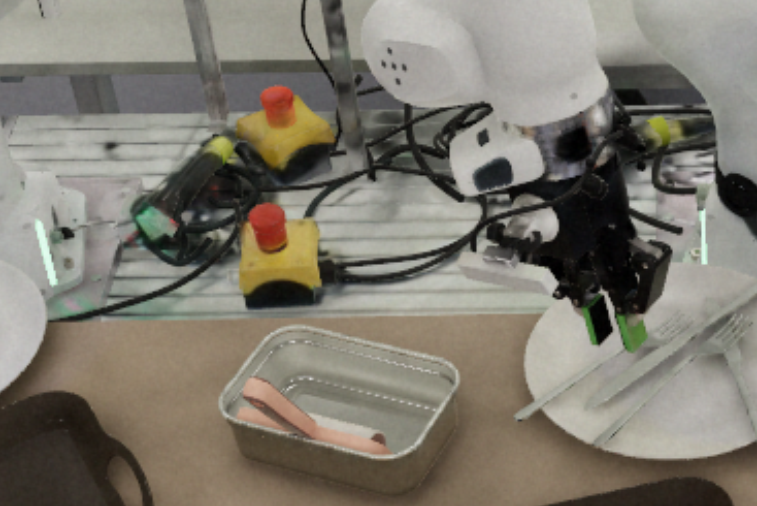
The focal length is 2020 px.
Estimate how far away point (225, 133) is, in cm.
225.9
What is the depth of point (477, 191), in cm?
151.5
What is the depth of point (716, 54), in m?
1.828
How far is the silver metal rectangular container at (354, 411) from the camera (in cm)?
172.6
